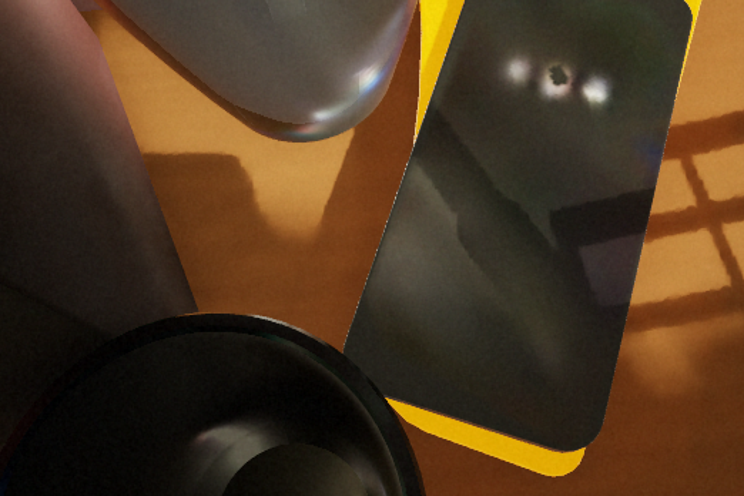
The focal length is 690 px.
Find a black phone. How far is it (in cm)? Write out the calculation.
Position in the image: (515, 126)
Opposite edges: (402, 177), (645, 232)
Span in the image = sqrt((645 - 402)^2 + (232 - 177)^2) = 249 px
Physical span: about 7.0 cm
Depth = focal length * physical span / span in the image = 690 * 7.0 / 249 = 19.4 cm
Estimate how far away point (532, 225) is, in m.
0.195
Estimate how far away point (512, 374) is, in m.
0.181
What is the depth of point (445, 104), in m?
0.210
